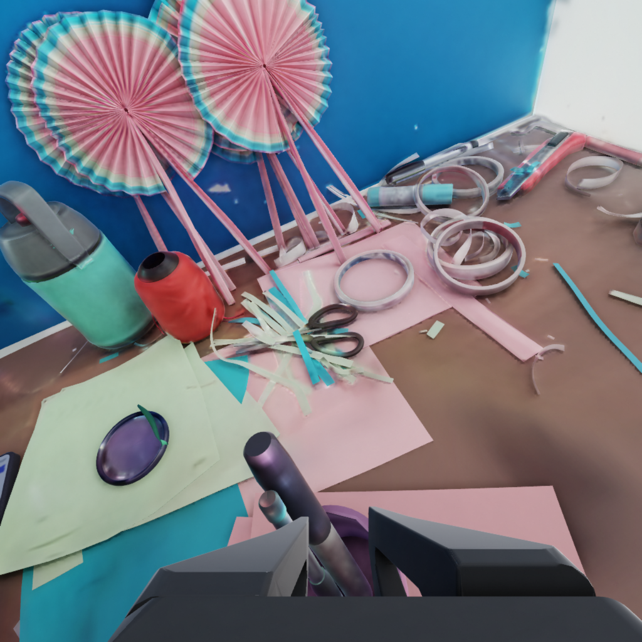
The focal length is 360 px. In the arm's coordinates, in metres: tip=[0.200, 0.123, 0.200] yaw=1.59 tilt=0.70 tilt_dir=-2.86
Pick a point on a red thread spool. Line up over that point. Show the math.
Red thread spool: pixel (172, 304)
Going straight down, the gripper lands at: (379, 574)
Gap right in the image ~ -0.181 m
Gap up in the image ~ 0.225 m
Image right, in the arm's axes = (cos(yaw), sin(yaw)) = (cos(1.59), sin(1.59)) = (-0.019, 1.000)
Image up, in the arm's axes = (-sin(yaw), cos(yaw)) = (-1.000, -0.019)
Move = gap right * image right + gap up * image up = -0.181 * (-0.019, 1.000) + 0.225 * (-1.000, -0.019) = (-0.222, -0.185) m
New position = tip + move = (0.200, 0.123) + (-0.222, -0.185) = (-0.022, -0.062) m
Length of the move = sqrt((-0.222)**2 + (-0.185)**2) = 0.289 m
Lined up before moving (within 0.02 m)? 0.289 >= 0.02, so no
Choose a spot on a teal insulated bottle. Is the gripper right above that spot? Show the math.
Teal insulated bottle: pixel (117, 306)
Going straight down, the gripper lands at: (379, 574)
Gap right in the image ~ -0.256 m
Gap up in the image ~ 0.244 m
Image right, in the arm's axes = (cos(yaw), sin(yaw)) = (cos(1.59), sin(1.59)) = (-0.019, 1.000)
Image up, in the arm's axes = (-sin(yaw), cos(yaw)) = (-1.000, -0.019)
Move = gap right * image right + gap up * image up = -0.256 * (-0.019, 1.000) + 0.244 * (-1.000, -0.019) = (-0.239, -0.261) m
New position = tip + move = (0.200, 0.123) + (-0.239, -0.261) = (-0.039, -0.138) m
Length of the move = sqrt((-0.239)**2 + (-0.261)**2) = 0.354 m
Lined up (within 0.02 m)? 0.354 >= 0.02, so no
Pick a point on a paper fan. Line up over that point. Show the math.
Paper fan: pixel (83, 88)
Going straight down, the gripper lands at: (379, 574)
Gap right in the image ~ -0.206 m
Gap up in the image ~ 0.344 m
Image right, in the arm's axes = (cos(yaw), sin(yaw)) = (cos(1.59), sin(1.59)) = (-0.019, 1.000)
Image up, in the arm's axes = (-sin(yaw), cos(yaw)) = (-1.000, -0.019)
Move = gap right * image right + gap up * image up = -0.206 * (-0.019, 1.000) + 0.344 * (-1.000, -0.019) = (-0.340, -0.213) m
New position = tip + move = (0.200, 0.123) + (-0.340, -0.213) = (-0.140, -0.090) m
Length of the move = sqrt((-0.340)**2 + (-0.213)**2) = 0.401 m
Lined up before moving (within 0.02 m)? 0.401 >= 0.02, so no
